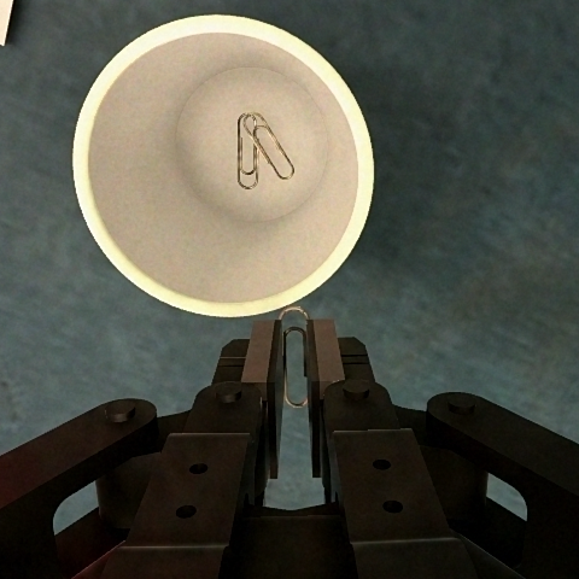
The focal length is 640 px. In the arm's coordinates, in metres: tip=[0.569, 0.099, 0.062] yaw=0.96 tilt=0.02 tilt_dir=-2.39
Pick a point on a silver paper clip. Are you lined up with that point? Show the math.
Silver paper clip: at (239, 155)
Where the gripper would land: (301, 251)
Error right in the image ≈ -0.023 m
Error up in the image ≈ 0.039 m
Image right, in the arm's axes = (cos(yaw), sin(yaw)) = (cos(0.96), sin(0.96)) = (0.574, 0.819)
Image up, in the arm's axes = (-sin(yaw), cos(yaw)) = (-0.819, 0.574)
Move = error right × image right + error up × image up = -0.023 × (0.574, 0.819) + 0.039 × (-0.819, 0.574) = (-0.045, 0.004) m
Target = tip + move = (0.569, 0.099) + (-0.045, 0.004) = (0.524, 0.103) m
Distance to move = √((-0.045)² + 0.004²) = 0.045 m
Lined up (within 0.02 m)? 0.045 ≥ 0.02, so no
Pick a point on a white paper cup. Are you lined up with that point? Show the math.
White paper cup: at (185, 97)
Where the gripper would land: (301, 251)
Error right in the image ≈ -0.040 m
Error up in the image ≈ 0.060 m
Image right, in the arm's axes = (cos(yaw), sin(yaw)) = (cos(0.96), sin(0.96)) = (0.574, 0.819)
Image up, in the arm's axes = (-sin(yaw), cos(yaw)) = (-0.819, 0.574)
Move = error right × image right + error up × image up = -0.040 × (0.574, 0.819) + 0.060 × (-0.819, 0.574) = (-0.072, 0.002) m
Target = tip + move = (0.569, 0.099) + (-0.072, 0.002) = (0.497, 0.101) m
Distance to move = √((-0.072)² + 0.002²) = 0.072 m
Lined up (within 0.02 m)? 0.072 ≥ 0.02, so no
